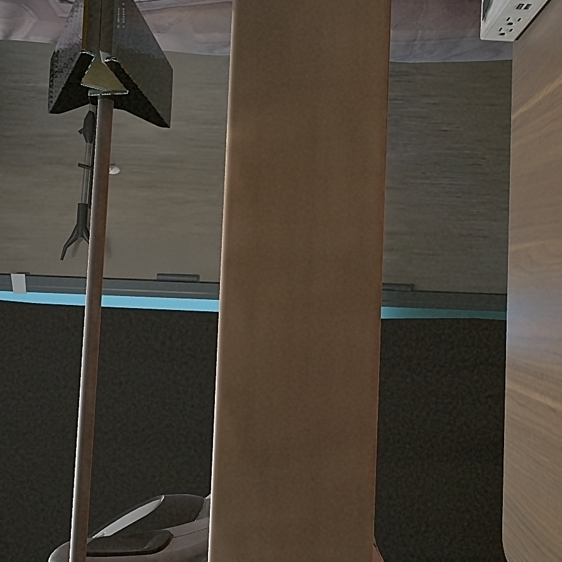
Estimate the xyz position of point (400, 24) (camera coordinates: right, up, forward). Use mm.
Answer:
(170, 364, 942)

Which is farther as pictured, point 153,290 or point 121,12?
point 153,290

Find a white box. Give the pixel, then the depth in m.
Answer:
(515, 9), 0.757 m

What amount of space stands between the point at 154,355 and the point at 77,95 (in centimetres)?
190.6

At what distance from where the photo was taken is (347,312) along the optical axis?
0.368ft

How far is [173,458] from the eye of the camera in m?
1.971

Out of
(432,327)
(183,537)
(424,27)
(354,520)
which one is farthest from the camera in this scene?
(432,327)

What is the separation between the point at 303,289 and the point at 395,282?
194.4cm

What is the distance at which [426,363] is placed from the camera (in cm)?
198.6

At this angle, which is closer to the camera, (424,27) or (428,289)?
(424,27)

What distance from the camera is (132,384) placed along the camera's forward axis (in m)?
2.004

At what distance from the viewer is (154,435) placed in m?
1.994

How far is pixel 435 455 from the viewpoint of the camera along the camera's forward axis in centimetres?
196.2

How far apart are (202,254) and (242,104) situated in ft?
6.393

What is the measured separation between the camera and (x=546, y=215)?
0.730 meters

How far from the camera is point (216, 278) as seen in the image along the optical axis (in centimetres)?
204.4

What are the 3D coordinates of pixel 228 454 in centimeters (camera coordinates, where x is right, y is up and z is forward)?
(-0.9, -2.9, 11.2)

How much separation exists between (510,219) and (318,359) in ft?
2.626
